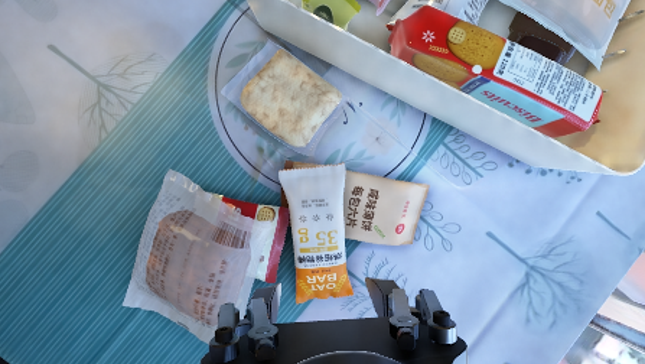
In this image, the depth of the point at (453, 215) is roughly thirty centimetres.
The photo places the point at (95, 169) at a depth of twenty-nine centimetres.
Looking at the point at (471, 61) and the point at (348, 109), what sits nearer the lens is the point at (471, 61).
